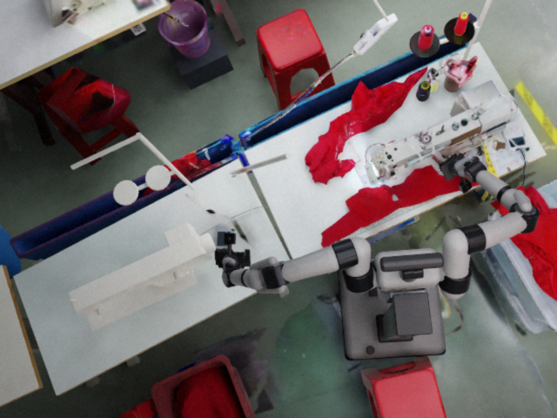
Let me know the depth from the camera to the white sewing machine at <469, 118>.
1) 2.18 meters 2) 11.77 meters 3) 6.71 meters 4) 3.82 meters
1
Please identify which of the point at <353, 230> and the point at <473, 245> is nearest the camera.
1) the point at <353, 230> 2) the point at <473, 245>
2
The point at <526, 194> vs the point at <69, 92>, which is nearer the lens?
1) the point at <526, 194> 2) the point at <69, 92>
1
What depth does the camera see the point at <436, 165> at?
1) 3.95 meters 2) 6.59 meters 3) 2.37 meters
3
